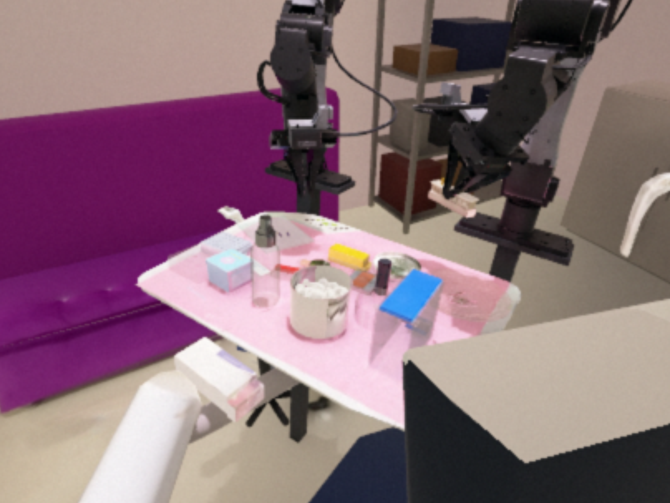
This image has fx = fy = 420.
Prompt: I'm trying to tell which is farther from the camera, the clear pump spray bottle @ (269, 297) or the clear blue-lidded dispenser box @ (413, 322).
Response: the clear pump spray bottle

Prompt: I'm trying to tell which is farther from the camera, pixel (246, 369) or pixel (538, 200).
Response: pixel (538, 200)

Prompt: I'm trying to tell which is farther from the camera, the metal jar @ (334, 322) or pixel (440, 190).
Response: pixel (440, 190)

Prompt: I'm trying to tell which is farther from the camera, pixel (514, 128) or the light blue square box @ (234, 274).
Response: the light blue square box @ (234, 274)

Prompt: I'm trying to tell which is farther from the camera, pixel (445, 98) or pixel (425, 131).
Response: pixel (425, 131)

Prompt: The clear blue-lidded dispenser box @ (413, 322) and the clear pump spray bottle @ (269, 297): distance? Answer in centimetres.
Response: 20.8 cm

Prompt: Camera distance of pixel (569, 249)? Answer in centimetres.
Response: 73.7 cm

